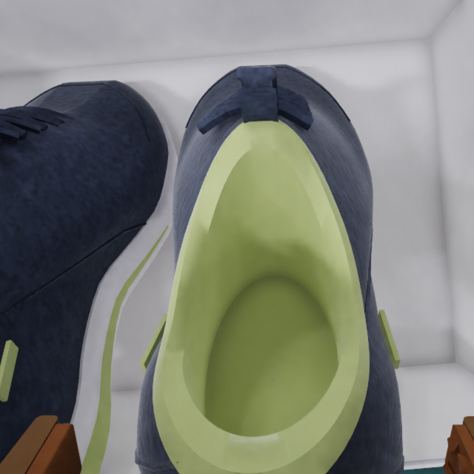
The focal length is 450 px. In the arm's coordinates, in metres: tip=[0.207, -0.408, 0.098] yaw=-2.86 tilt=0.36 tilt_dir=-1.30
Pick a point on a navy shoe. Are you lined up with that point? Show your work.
Navy shoe: pixel (285, 364)
Spot straight below the gripper: (264, 343)
Offset right in the image ≈ 0.008 m
Offset up in the image ≈ -0.005 m
Image right, in the arm's axes = (cos(yaw), sin(yaw)) = (cos(-2.86), sin(-2.86)) = (-0.961, -0.278)
Image up, in the arm's axes = (-sin(yaw), cos(yaw)) = (0.278, -0.961)
Move = offset right · image right + offset up · image up = 0.008 · (-0.961, -0.278) + (-0.005) · (0.278, -0.961) = (-0.009, 0.003) m
Goal = tip + move = (0.207, -0.408) + (-0.009, 0.003) = (0.198, -0.405) m
Distance to move = √((-0.009)² + 0.003²) = 0.009 m
Lined up (within 0.02 m)? 0.009 < 0.02, so yes
